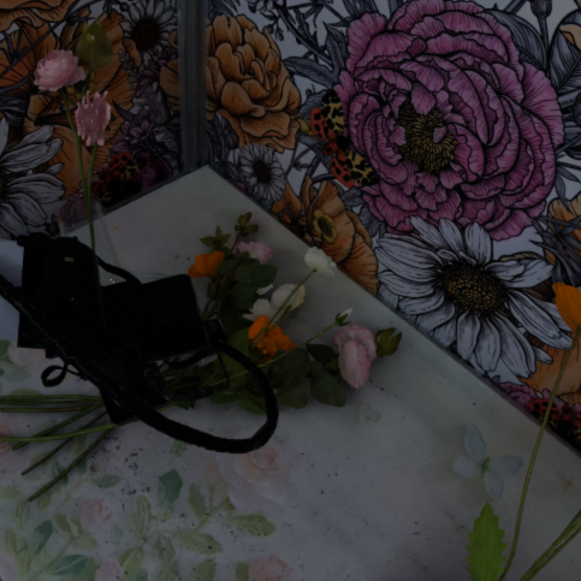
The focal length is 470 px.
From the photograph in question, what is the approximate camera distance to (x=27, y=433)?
56.5 cm

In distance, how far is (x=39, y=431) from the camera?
57.1cm

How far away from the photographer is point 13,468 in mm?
531

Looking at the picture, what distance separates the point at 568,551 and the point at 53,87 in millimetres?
911

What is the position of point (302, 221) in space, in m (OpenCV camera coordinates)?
(0.022, -0.126, 0.859)

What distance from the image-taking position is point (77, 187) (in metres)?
0.82

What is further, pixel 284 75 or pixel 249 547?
pixel 284 75

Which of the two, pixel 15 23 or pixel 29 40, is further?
pixel 29 40

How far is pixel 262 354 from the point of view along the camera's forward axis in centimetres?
66.4

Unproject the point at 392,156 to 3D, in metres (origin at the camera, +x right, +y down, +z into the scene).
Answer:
(0.144, -0.185, 0.627)

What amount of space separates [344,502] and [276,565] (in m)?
0.12

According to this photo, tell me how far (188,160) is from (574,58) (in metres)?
0.81

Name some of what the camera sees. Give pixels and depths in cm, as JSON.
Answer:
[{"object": "pale pink flower spray", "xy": [355, 357], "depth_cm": 61.9}, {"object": "white flower", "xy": [284, 301], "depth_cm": 67.5}, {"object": "pink peony spray", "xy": [93, 49], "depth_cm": 48.5}]

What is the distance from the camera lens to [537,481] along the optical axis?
1.919 ft

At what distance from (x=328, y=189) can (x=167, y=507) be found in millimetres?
540

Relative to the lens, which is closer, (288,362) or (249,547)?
(249,547)

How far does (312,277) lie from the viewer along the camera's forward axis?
79.6 centimetres

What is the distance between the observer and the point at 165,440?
59.3cm
